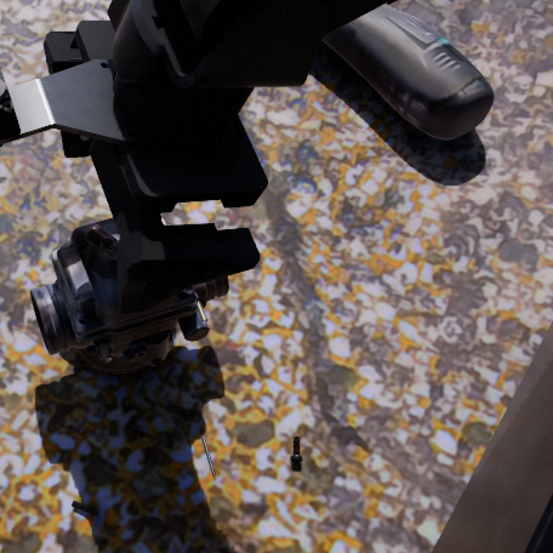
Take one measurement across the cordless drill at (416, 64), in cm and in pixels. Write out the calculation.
Real size ≈ 5.4 cm
Edges: (384, 98), (442, 37)
Size in the image = √((442 - 384)² + (98 - 37)²) = 84 px
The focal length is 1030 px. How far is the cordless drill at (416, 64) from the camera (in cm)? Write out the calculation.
Distance = focal length × real size / size in the image = 1030 × 5.4 / 84 = 66.2 cm
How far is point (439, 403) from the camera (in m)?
0.619
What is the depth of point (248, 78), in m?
0.405
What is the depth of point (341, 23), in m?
0.408
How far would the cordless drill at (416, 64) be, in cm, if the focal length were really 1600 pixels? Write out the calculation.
Distance = focal length × real size / size in the image = 1600 × 5.4 / 84 = 102.9 cm
